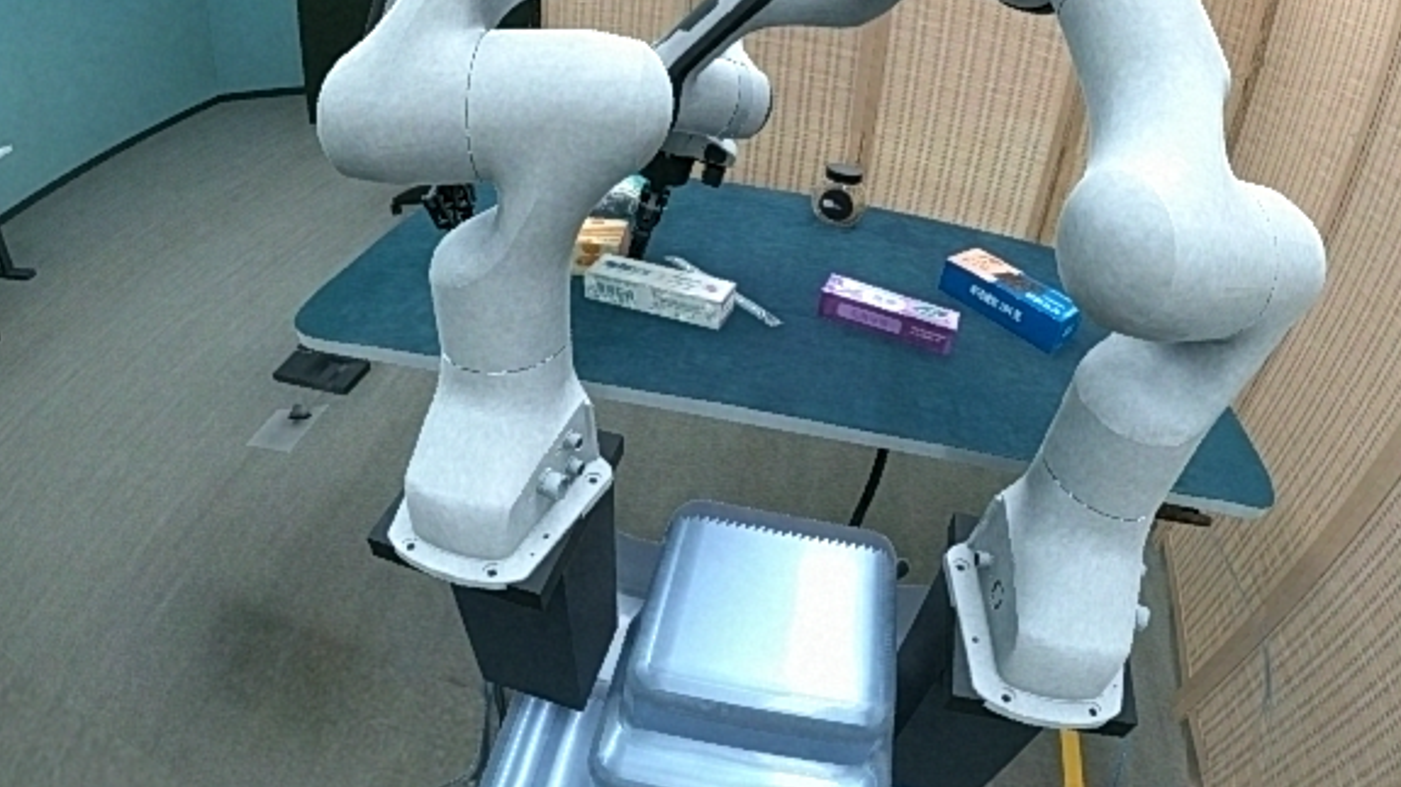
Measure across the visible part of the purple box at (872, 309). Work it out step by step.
Actual size ≈ 18.5 cm
Endpoints: (821, 293), (955, 335)
Apparent size = √((955 - 821)² + (335 - 293)²) = 140 px
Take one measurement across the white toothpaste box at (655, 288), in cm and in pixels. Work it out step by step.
Actual size ≈ 20.1 cm
Endpoints: (585, 271), (733, 308)
Apparent size = √((733 - 585)² + (308 - 271)²) = 153 px
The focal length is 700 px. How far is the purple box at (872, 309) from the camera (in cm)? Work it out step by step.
Depth = focal length · actual size / apparent size = 700 · 18.5 / 140 = 92.5 cm
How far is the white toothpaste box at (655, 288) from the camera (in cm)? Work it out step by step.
Depth = focal length · actual size / apparent size = 700 · 20.1 / 153 = 92.0 cm
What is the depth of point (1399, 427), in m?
0.78
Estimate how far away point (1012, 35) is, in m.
1.30
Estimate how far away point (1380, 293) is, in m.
0.88
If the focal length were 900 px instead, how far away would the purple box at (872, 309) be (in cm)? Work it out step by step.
Depth = focal length · actual size / apparent size = 900 · 18.5 / 140 = 118.9 cm
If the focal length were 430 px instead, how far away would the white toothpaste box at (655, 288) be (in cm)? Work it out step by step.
Depth = focal length · actual size / apparent size = 430 · 20.1 / 153 = 56.5 cm
